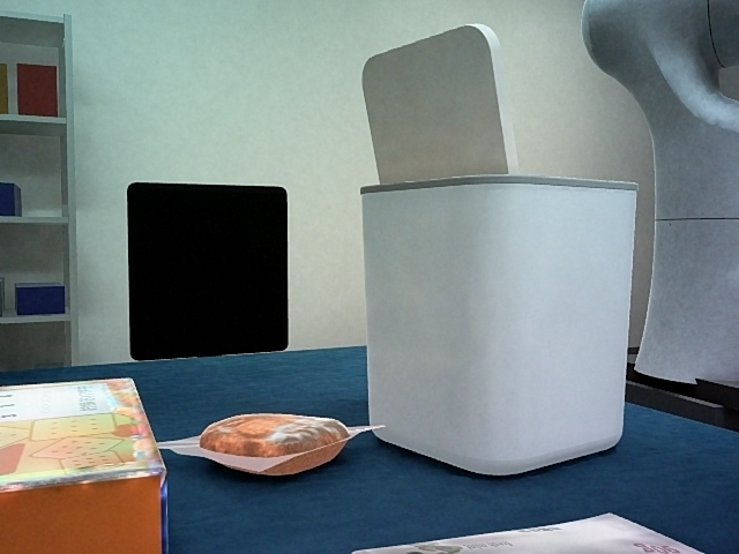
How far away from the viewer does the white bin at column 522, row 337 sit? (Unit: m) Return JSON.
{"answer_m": 0.402}

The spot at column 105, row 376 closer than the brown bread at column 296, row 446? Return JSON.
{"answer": false}

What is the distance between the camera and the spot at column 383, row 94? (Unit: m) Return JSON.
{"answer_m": 0.468}

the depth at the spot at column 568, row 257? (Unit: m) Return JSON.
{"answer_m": 0.419}

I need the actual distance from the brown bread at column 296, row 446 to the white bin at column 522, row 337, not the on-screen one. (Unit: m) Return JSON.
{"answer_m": 0.137}

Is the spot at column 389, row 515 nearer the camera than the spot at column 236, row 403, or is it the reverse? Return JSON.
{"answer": "spot at column 389, row 515"}

